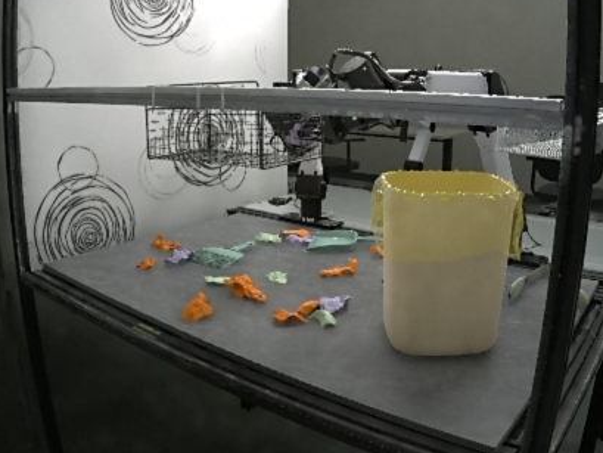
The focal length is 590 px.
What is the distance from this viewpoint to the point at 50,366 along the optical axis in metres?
2.333

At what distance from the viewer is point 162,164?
65.54 inches

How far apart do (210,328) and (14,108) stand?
718 mm

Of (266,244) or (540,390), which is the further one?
(266,244)

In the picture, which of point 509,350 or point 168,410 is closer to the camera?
point 509,350

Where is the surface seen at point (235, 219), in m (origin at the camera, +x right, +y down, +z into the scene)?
(-0.203, -0.022, 1.789)

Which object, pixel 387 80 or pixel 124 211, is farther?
pixel 124 211

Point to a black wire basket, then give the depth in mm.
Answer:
(260, 129), 792 mm

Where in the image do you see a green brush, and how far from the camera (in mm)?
(210, 254), 1413 mm

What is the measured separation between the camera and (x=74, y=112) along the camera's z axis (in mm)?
1405

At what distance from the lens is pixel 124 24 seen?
146.8 cm

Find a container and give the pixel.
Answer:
(443, 208)

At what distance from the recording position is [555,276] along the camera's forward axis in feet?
1.792

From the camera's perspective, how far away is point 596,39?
47.3 centimetres

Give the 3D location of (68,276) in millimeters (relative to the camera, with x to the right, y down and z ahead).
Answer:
(-526, 120, 1256)

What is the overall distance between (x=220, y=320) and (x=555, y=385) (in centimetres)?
64.1

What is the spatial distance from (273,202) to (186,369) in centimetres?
103.3

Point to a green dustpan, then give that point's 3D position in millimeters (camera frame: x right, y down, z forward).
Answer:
[351, 238], at (134, 32, 1564)

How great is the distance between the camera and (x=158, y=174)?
5.441ft

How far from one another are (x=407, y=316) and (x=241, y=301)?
0.379m

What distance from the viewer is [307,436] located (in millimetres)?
1942
